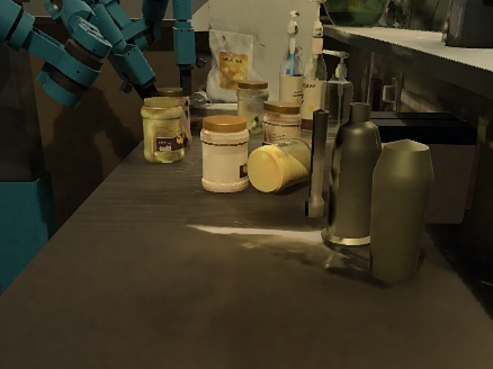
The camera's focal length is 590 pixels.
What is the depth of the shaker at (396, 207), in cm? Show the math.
True span ≈ 20.3 cm
Endpoints: (383, 281), (410, 139)
Apparent span = √((410 - 383)² + (281 - 139)²) = 145 px
Depth = focal length × true span / apparent span = 590 × 20.3 / 145 = 82.6 cm
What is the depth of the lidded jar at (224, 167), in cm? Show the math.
True span ≈ 11.6 cm
Endpoints: (224, 137), (224, 193)
Apparent span = 193 - 137 = 56 px
Depth = focal length × true span / apparent span = 590 × 11.6 / 56 = 122.2 cm
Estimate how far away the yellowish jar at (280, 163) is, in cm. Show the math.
True span ≈ 9.1 cm
Endpoints: (275, 144), (286, 186)
Apparent span = √((286 - 275)² + (186 - 144)²) = 43 px
Depth = focal length × true span / apparent span = 590 × 9.1 / 43 = 124.9 cm
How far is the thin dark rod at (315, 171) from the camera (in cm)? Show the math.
True span ≈ 19.6 cm
Endpoints: (313, 216), (319, 109)
Apparent span = √((319 - 313)² + (216 - 109)²) = 107 px
Depth = focal length × true span / apparent span = 590 × 19.6 / 107 = 108.1 cm
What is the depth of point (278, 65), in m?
2.013
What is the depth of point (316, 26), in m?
1.776
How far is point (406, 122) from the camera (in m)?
1.046
